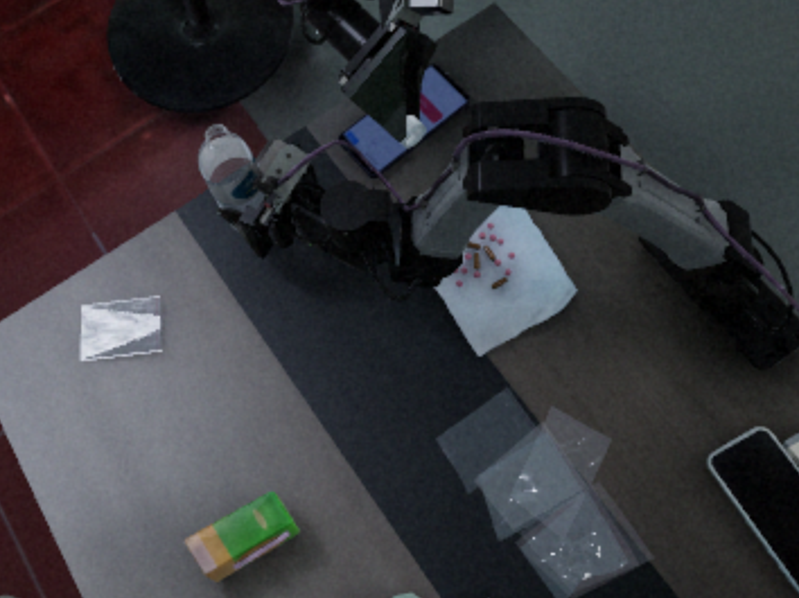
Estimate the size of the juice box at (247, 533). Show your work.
Actual span: about 10.6 cm
Endpoints: (196, 563), (286, 511)
Span in the image = sqrt((286 - 196)^2 + (563 - 511)^2) = 104 px
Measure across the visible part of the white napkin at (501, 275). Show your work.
Actual span: about 14.1 cm
Endpoints: (449, 308), (550, 246)
Span in the image = sqrt((550 - 449)^2 + (308 - 246)^2) = 119 px
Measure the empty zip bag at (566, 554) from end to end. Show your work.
Actual span: about 8.7 cm
Endpoints: (539, 573), (609, 527)
Span in the image = sqrt((609 - 539)^2 + (573 - 527)^2) = 84 px
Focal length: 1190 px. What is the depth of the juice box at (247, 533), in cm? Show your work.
Distance = focal length * actual span / span in the image = 1190 * 10.6 / 104 = 121.3 cm
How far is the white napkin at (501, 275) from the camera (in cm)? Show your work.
Distance = focal length * actual span / span in the image = 1190 * 14.1 / 119 = 141.0 cm
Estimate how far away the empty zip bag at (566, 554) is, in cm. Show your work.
Distance = focal length * actual span / span in the image = 1190 * 8.7 / 84 = 123.2 cm
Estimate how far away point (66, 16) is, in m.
2.62
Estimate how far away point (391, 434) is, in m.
1.32
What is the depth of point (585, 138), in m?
1.06
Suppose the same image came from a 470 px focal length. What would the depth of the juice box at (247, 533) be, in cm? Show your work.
Distance = focal length * actual span / span in the image = 470 * 10.6 / 104 = 47.9 cm
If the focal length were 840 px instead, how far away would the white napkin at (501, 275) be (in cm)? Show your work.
Distance = focal length * actual span / span in the image = 840 * 14.1 / 119 = 99.5 cm
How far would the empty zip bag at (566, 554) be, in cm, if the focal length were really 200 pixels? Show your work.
Distance = focal length * actual span / span in the image = 200 * 8.7 / 84 = 20.7 cm
